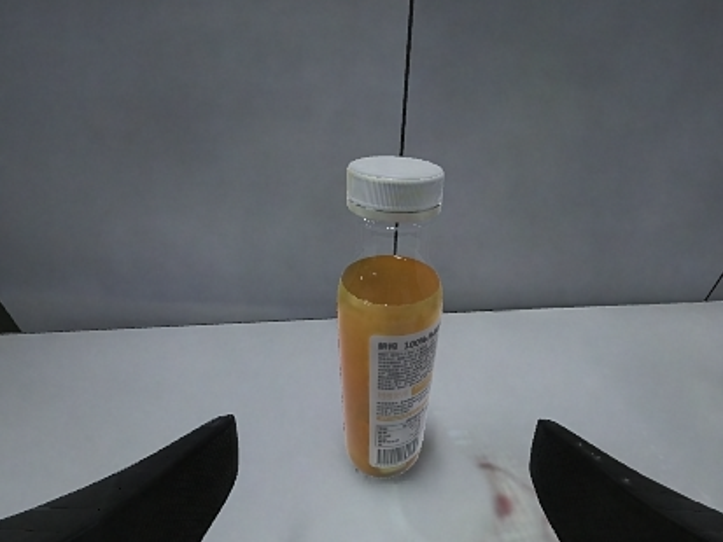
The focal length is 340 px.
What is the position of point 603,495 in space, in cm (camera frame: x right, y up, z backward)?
(5.8, -5.4, -6.8)

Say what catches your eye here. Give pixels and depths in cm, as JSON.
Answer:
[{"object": "orange juice bottle", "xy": [410, 303], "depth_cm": 14.3}]

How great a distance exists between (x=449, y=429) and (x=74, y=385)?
29.6 cm

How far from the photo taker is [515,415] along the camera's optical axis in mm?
244

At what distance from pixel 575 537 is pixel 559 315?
0.328 metres

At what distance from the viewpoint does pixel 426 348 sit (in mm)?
157

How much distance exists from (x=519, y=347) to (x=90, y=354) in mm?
391

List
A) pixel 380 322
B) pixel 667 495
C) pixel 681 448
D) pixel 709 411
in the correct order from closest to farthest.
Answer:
pixel 667 495
pixel 380 322
pixel 681 448
pixel 709 411

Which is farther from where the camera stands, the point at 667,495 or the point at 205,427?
the point at 205,427

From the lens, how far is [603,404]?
0.248m

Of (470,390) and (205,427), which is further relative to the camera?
(470,390)

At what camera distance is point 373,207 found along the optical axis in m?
0.129

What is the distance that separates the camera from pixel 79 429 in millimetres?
256

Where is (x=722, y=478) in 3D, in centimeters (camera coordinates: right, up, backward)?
(25.0, -14.5, -18.9)

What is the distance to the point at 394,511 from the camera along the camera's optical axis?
19.0 cm

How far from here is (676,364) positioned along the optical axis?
0.283m

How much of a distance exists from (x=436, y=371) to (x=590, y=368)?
0.147 m

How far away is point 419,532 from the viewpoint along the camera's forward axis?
17.9 centimetres
